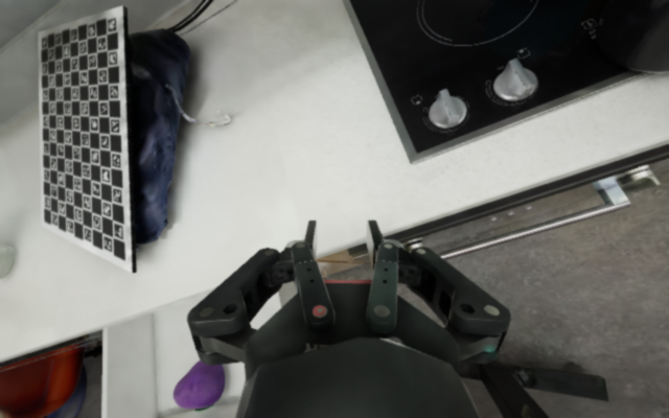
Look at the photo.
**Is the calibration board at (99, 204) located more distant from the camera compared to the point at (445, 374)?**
Yes

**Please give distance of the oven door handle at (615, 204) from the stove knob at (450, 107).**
About 45.5 cm

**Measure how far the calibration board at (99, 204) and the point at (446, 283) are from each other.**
About 51.5 cm

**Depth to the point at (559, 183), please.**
About 36.4 cm

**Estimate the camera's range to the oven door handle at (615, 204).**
About 46.0 cm

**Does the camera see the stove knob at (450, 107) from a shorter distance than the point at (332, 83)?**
Yes

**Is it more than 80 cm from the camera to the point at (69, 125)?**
No

